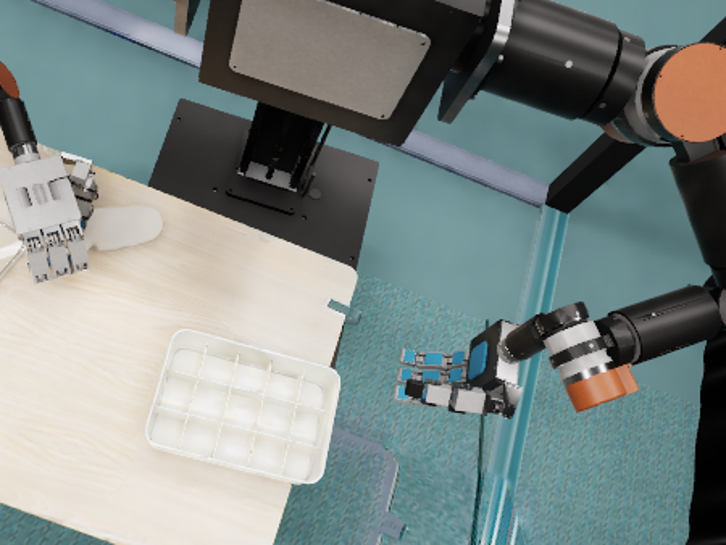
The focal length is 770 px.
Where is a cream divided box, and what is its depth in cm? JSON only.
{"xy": [199, 411], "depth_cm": 130.7}
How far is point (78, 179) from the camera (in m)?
1.251
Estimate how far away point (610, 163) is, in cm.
215.1
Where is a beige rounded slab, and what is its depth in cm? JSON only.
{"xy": [115, 237], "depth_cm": 138.9}
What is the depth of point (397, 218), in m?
2.309
